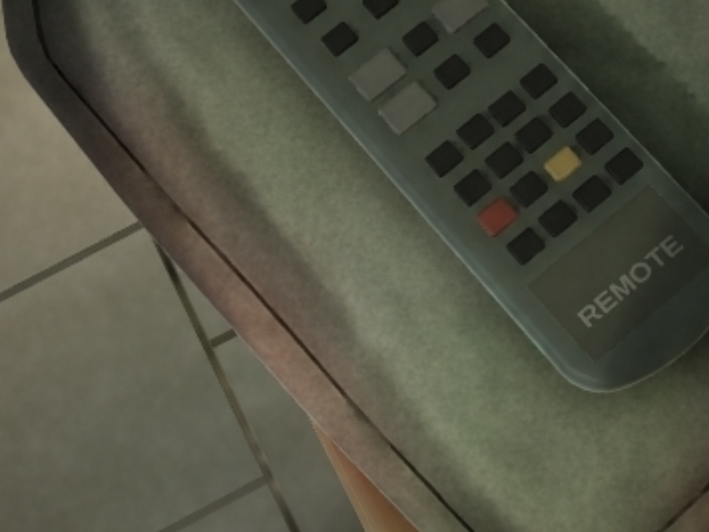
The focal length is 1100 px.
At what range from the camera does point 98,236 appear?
1230 mm

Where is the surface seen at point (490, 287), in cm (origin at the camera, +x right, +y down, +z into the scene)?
(2.9, 0.5, 22.8)

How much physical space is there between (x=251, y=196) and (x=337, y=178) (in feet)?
0.067

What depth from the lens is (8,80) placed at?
129.5 cm

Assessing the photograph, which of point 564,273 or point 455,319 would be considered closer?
point 564,273

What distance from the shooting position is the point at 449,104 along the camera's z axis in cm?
23.7

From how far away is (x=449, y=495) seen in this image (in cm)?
23.9

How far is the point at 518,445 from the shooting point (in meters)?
0.236

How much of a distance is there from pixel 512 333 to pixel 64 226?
41.67 inches

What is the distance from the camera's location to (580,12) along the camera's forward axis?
0.851ft

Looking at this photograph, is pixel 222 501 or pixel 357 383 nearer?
pixel 357 383

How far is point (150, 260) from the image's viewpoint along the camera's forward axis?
1.214 m

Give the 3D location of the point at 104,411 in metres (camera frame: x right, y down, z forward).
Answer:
(-0.261, 0.153, 1.180)

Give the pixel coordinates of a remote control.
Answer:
[451,146]

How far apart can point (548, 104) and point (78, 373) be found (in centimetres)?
102.8

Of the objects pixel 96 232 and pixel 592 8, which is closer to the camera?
pixel 592 8

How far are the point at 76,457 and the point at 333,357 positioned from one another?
982mm

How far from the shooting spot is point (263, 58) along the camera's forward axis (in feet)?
0.878
